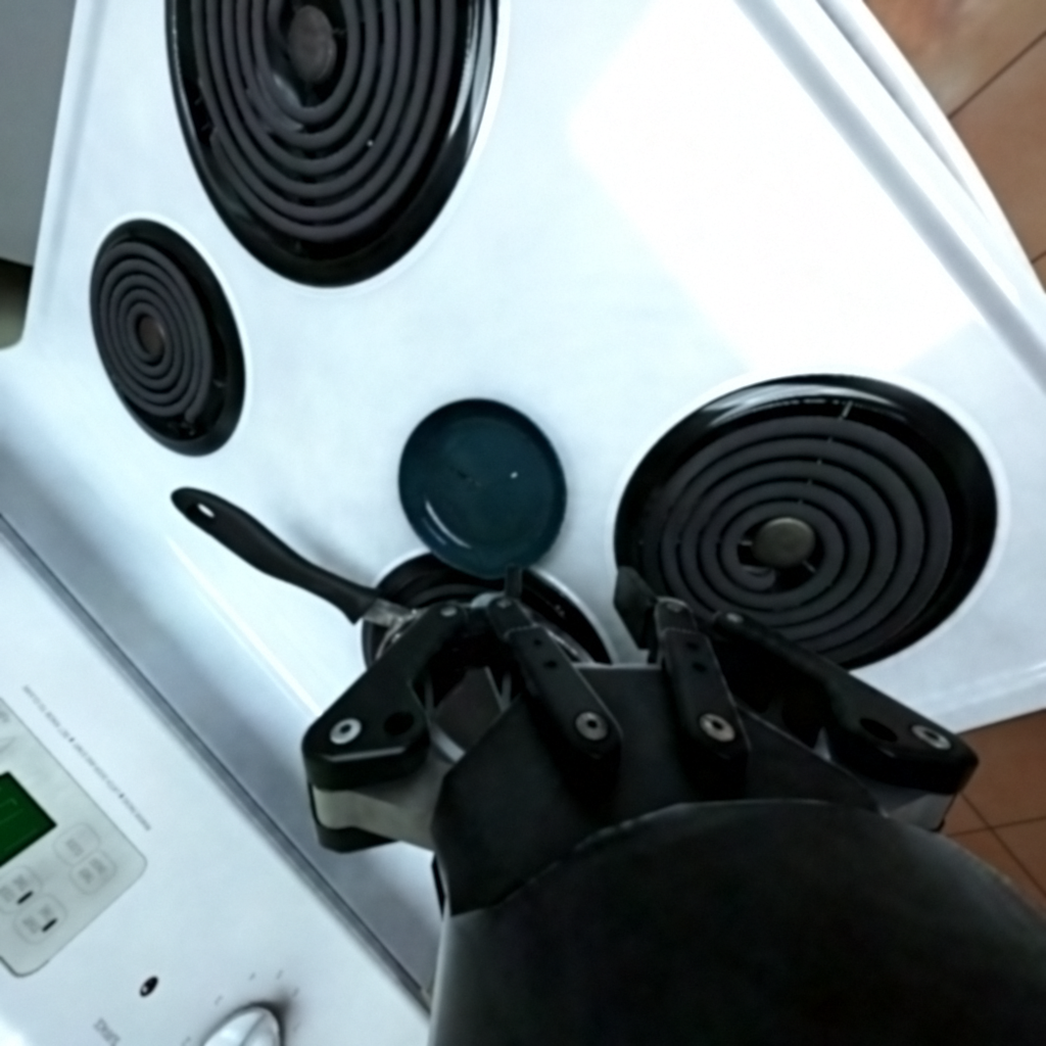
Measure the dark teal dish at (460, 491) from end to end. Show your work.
Actual size ≈ 12.7 cm
Endpoints: (403, 446), (562, 525)
Size in the image = √((562 − 403)² + (525 − 446)²) = 178 px
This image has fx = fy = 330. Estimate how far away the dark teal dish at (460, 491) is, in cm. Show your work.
Distance from the camera = focal length × actual size / size in the image = 330 × 12.7 / 178 = 23.5 cm
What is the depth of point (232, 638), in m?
0.347
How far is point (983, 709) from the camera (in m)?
0.192
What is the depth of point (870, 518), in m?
0.179
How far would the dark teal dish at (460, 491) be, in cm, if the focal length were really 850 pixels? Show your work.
Distance from the camera = focal length × actual size / size in the image = 850 × 12.7 / 178 = 60.6 cm
